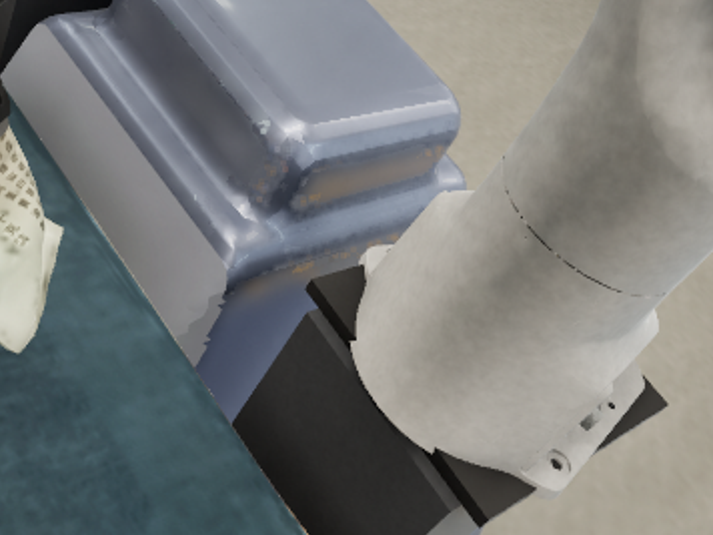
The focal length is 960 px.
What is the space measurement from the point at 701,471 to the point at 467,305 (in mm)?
1541

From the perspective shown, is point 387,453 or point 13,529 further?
point 387,453

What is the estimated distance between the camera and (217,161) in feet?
2.187

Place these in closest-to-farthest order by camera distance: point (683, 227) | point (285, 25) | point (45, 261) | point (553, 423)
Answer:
1. point (45, 261)
2. point (683, 227)
3. point (553, 423)
4. point (285, 25)

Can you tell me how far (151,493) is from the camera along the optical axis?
435 millimetres

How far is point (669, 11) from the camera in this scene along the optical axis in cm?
39.2

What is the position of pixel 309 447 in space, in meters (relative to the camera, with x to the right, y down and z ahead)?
(-0.029, 0.110, 0.585)

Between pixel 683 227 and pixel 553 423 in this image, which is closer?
pixel 683 227

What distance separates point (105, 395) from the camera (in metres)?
0.458

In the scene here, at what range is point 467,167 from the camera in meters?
2.195

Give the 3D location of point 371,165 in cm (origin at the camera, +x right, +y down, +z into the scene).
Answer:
(1.1, -7.4, 69.3)

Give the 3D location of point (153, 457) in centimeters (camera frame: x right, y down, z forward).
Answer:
(-9.5, 8.9, 44.8)

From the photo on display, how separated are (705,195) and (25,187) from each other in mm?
280

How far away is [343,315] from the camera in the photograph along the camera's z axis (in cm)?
55.9

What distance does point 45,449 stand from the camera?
0.425 meters

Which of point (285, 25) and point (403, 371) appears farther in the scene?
point (285, 25)

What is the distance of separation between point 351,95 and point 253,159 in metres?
0.090

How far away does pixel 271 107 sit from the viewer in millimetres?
635

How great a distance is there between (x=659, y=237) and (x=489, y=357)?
0.110m

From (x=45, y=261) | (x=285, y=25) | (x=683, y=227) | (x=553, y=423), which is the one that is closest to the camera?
(x=45, y=261)

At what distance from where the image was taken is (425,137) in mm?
722

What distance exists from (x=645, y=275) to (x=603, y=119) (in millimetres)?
80

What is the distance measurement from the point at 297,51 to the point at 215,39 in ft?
0.201
